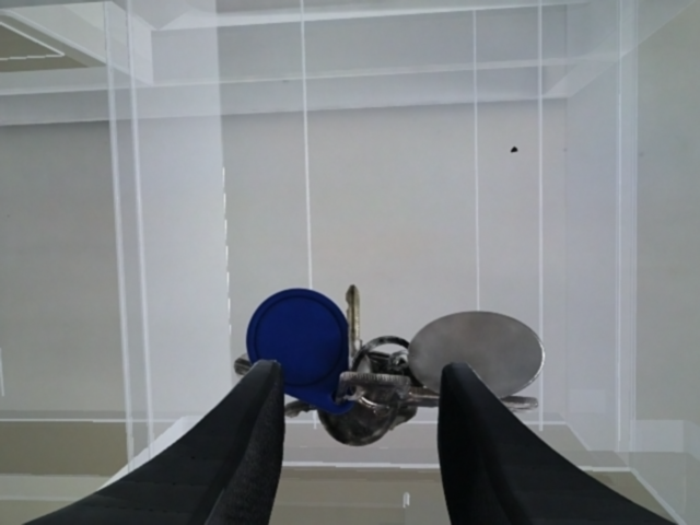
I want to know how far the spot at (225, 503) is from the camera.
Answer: 0.075 m
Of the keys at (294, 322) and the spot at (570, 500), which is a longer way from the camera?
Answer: The keys at (294, 322)
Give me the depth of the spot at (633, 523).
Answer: 0.066 m
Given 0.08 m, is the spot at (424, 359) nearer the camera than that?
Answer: No
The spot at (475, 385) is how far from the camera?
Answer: 0.108 m
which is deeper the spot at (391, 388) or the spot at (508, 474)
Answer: The spot at (391, 388)
